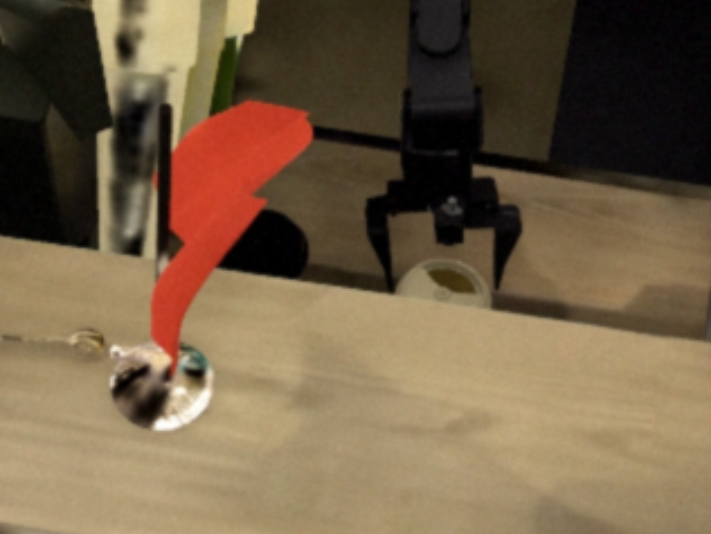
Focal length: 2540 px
[INFO] which farther pixel (x=653, y=170) or pixel (x=415, y=181): pixel (x=653, y=170)
[INFO] Distance (pixel (x=111, y=68), pixel (x=415, y=181)) (meters): 0.37
[INFO] closest to lens, pixel (x=453, y=269) or pixel (x=212, y=143): pixel (x=212, y=143)
